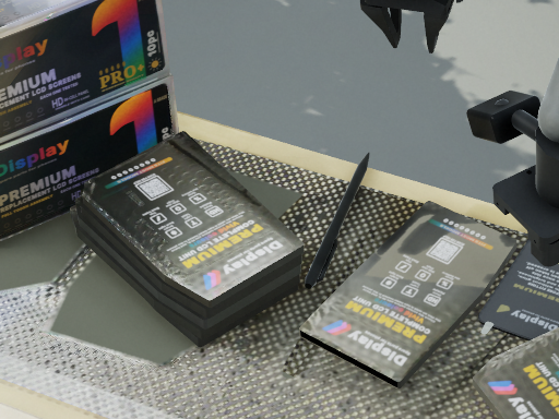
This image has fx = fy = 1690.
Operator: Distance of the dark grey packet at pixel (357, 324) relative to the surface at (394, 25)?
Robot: 30 cm
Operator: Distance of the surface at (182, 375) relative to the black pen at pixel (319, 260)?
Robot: 16 cm
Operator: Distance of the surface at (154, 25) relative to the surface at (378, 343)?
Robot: 32 cm
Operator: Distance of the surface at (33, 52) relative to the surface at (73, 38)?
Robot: 4 cm
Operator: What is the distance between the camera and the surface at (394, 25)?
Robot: 148 cm
